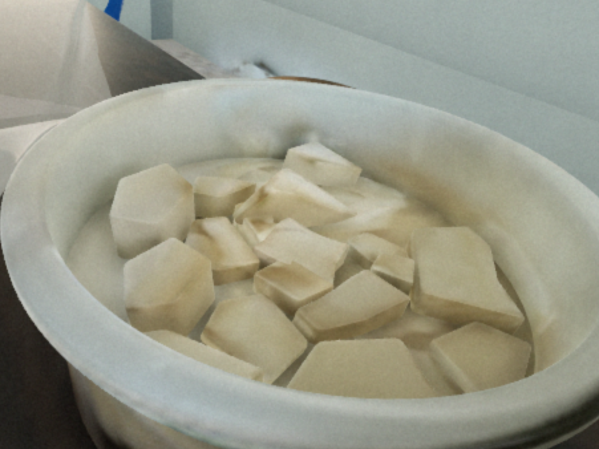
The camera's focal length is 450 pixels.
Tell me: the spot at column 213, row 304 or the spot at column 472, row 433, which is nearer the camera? the spot at column 472, row 433
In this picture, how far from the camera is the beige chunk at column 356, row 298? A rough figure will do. 18 cm
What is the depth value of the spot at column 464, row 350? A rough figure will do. 17 cm
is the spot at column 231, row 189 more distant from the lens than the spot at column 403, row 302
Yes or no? yes
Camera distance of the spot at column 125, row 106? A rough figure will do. 21 cm
